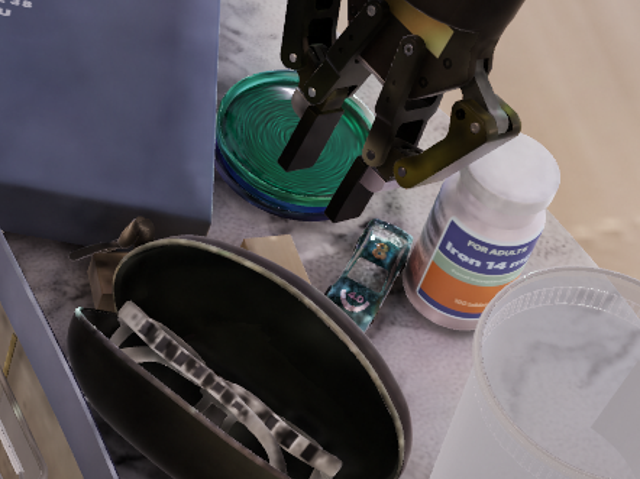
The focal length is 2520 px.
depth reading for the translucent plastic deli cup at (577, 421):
1.2 metres
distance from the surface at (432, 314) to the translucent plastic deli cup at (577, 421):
0.1 metres
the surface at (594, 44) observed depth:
2.6 metres
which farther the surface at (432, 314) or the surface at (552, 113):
the surface at (552, 113)
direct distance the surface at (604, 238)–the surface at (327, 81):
1.3 metres
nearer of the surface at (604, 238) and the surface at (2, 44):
the surface at (2, 44)
